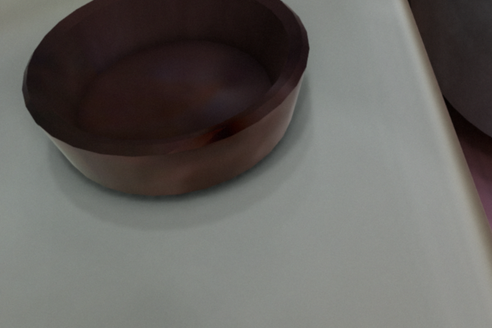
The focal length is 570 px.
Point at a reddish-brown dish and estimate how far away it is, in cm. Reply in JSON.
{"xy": [128, 110], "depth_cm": 19.0}
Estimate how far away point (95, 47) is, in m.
0.204
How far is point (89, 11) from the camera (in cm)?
20.0
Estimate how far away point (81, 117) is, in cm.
19.0
